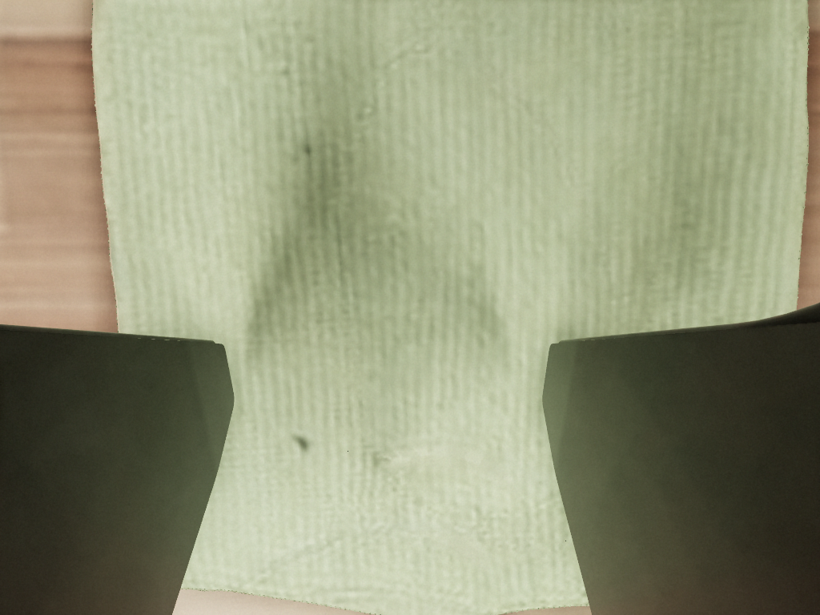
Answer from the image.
Input: How far ahead of the fingertips is point (508,295), measured along the gripper's pointing direction?
Output: 0.013 m
Input: How far ahead of the fingertips is point (102,280), measured along the gripper's pointing direction?
Output: 0.021 m
Input: How far ahead of the fingertips is point (444,244), measured along the gripper's pointing direction?
Output: 0.017 m
Input: The gripper needs to line up with point (444,244); what side-to-side move does that take?
Output: right by 0.009 m
Input: Right or left: which way to slide the gripper toward point (102,280)?
Output: left
Input: Point (508,295) is to the right of the end effector, true?
Output: yes
